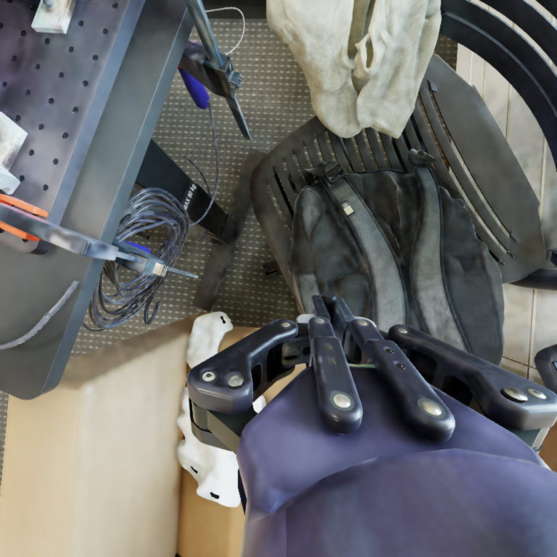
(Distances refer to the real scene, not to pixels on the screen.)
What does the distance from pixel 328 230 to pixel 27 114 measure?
0.383 meters

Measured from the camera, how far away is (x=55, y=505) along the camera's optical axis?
26.0cm

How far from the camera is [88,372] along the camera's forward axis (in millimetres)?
298

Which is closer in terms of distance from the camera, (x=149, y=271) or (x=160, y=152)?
(x=149, y=271)

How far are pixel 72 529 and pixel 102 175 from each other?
384mm

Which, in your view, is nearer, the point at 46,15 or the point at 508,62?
the point at 46,15

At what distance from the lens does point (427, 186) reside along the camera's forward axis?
0.391m

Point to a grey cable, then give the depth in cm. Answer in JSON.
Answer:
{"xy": [7, 345], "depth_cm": 20.3}

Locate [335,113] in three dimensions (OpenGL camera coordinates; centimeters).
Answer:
(10.0, 28.9, -41.0)

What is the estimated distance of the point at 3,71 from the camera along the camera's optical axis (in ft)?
0.719

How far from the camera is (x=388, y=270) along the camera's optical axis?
39.2cm

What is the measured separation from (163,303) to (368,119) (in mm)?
883

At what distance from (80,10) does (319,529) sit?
386 mm

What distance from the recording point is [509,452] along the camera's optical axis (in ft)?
0.205

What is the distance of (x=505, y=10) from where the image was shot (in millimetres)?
308

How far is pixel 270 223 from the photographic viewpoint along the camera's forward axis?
1.590ft

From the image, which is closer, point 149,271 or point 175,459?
point 149,271

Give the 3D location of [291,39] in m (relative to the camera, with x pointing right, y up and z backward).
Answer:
(0.017, 0.309, -0.303)
